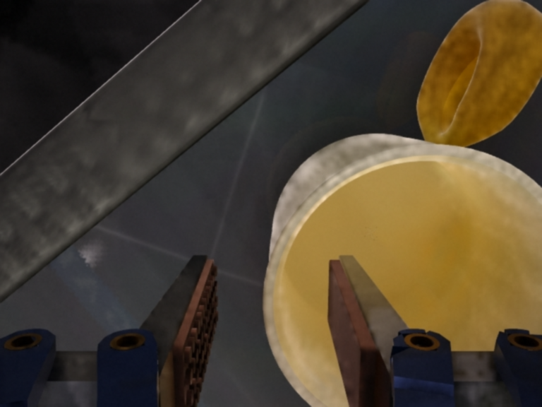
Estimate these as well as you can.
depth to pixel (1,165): 57 centimeters
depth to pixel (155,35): 54 centimeters
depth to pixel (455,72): 18 centimeters
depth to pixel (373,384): 10 centimeters
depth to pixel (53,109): 56 centimeters
